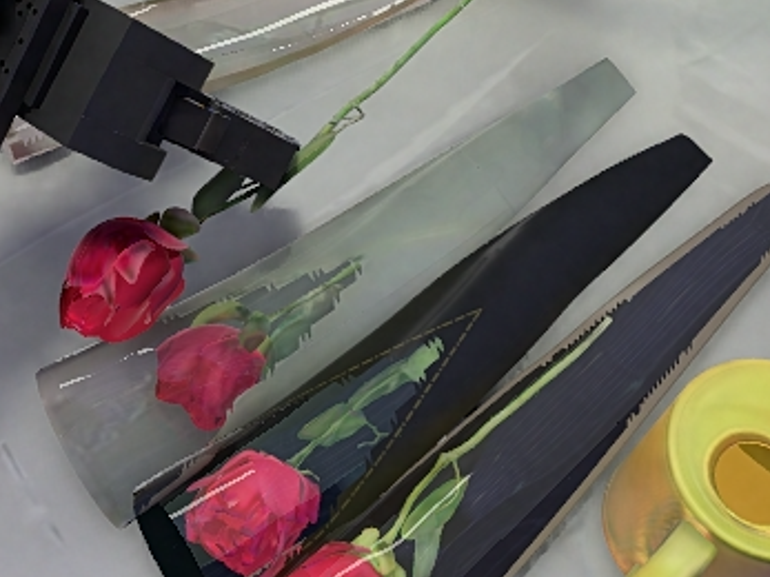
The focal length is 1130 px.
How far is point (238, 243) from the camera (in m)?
0.685
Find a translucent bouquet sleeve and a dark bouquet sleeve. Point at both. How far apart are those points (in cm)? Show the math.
Translucent bouquet sleeve: pixel (163, 389), depth ≈ 57.1 cm
Dark bouquet sleeve: pixel (429, 524), depth ≈ 54.9 cm
Offset across the image ≈ 14.7 cm
Depth offset = 57.1 - 54.9 = 2.2 cm
Straight-line distance = √(offset across the image² + depth offset²) = √(14.7² + 2.2²) = 14.9 cm
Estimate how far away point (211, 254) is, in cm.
68.0
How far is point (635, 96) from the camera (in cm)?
76.4
